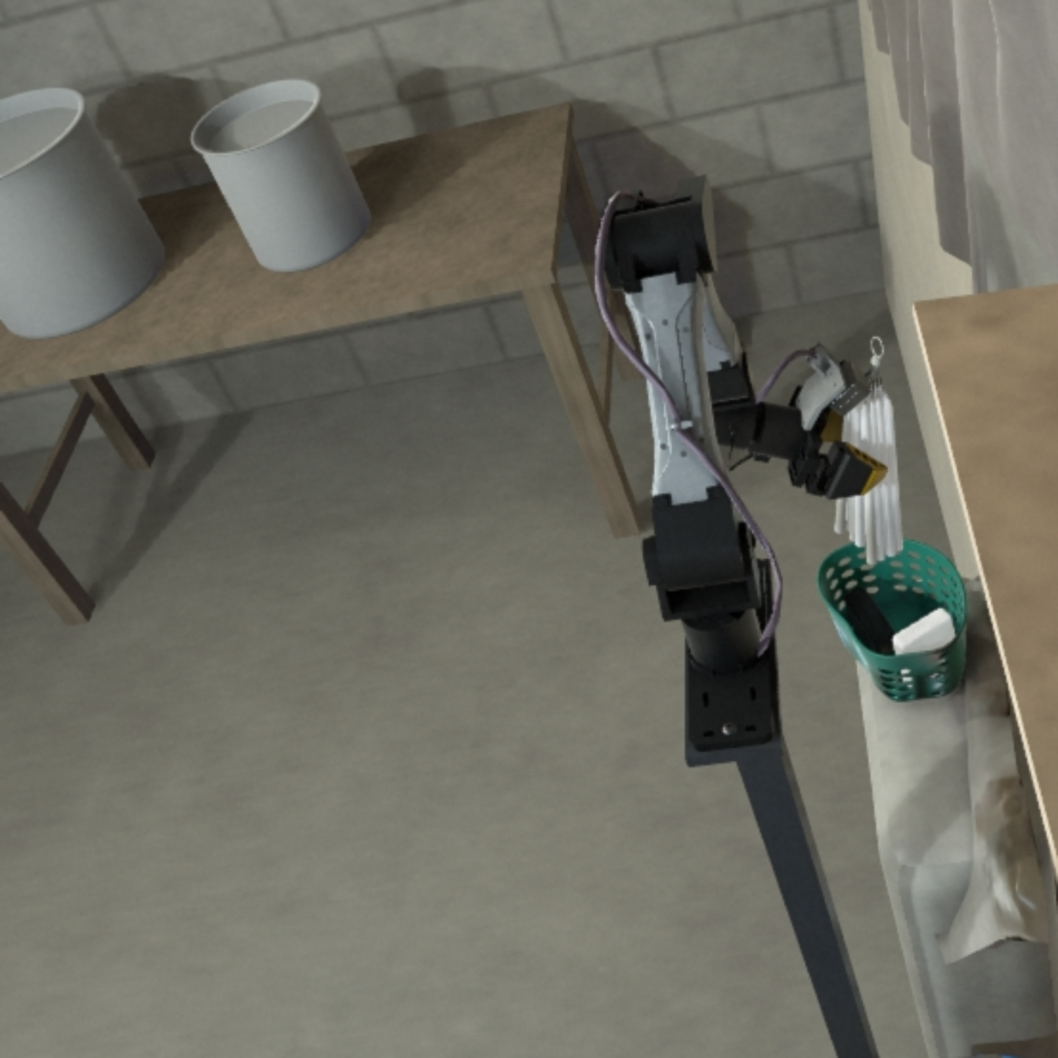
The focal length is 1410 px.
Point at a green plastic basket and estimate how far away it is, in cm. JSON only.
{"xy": [888, 597], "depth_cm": 180.0}
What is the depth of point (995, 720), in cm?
160.3
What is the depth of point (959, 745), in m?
1.63
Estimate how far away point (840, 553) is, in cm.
175.2
